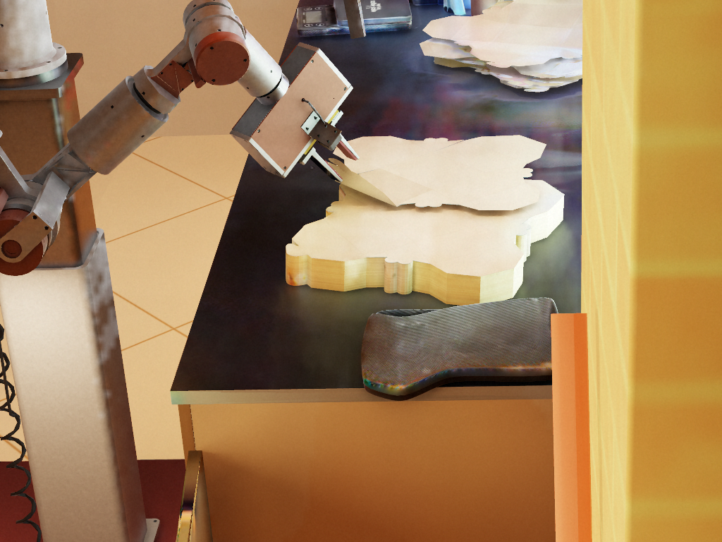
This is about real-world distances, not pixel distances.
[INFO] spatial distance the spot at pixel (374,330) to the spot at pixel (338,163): 1 ft.
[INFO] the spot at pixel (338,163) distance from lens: 7 ft.
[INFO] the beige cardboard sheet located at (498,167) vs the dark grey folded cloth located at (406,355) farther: The beige cardboard sheet.
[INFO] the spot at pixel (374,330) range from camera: 6 ft.
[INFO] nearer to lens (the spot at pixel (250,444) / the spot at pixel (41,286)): The spot at pixel (250,444).
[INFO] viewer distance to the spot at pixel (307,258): 7 ft.
